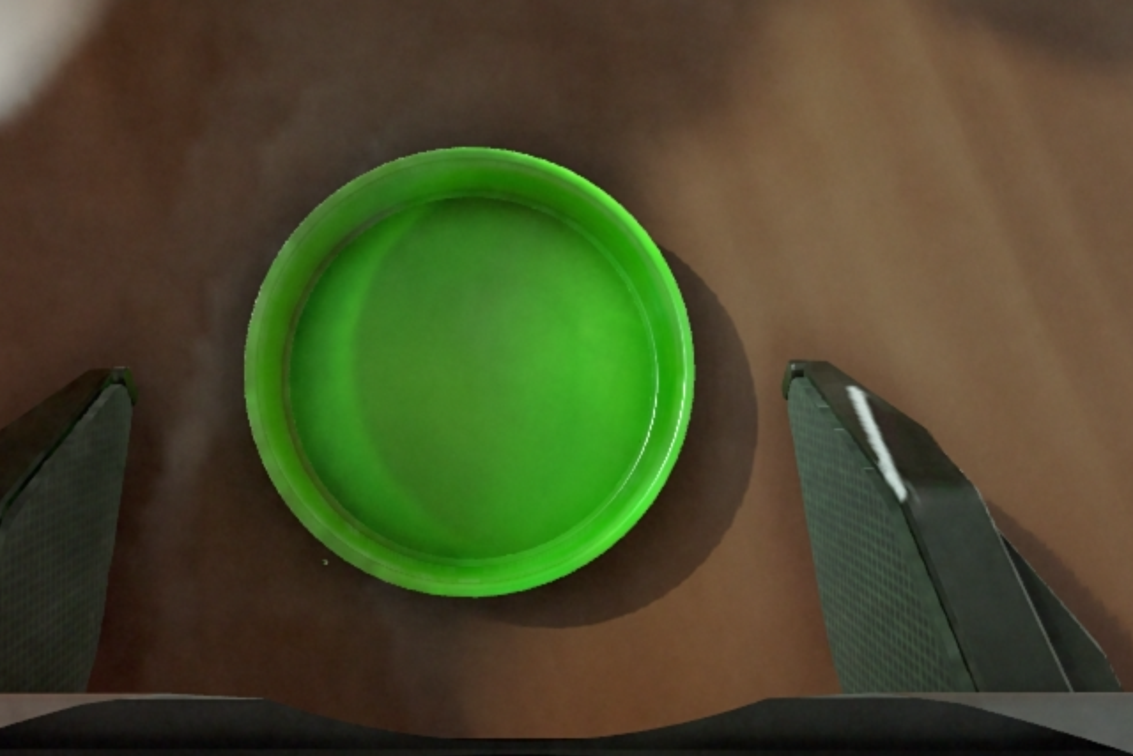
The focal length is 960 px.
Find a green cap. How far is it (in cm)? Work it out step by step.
Position in the image: (464, 356)
Opposite edges: (244, 371), (693, 371)
Size in pixels = 693 - 244 = 449 px
Physical size ≈ 5.8 cm
Distance from the camera = focal length · physical size / size in pixels = 960 · 5.8 / 449 = 12.4 cm
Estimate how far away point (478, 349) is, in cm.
13.4
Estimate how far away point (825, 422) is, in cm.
10.4
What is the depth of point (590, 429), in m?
0.132
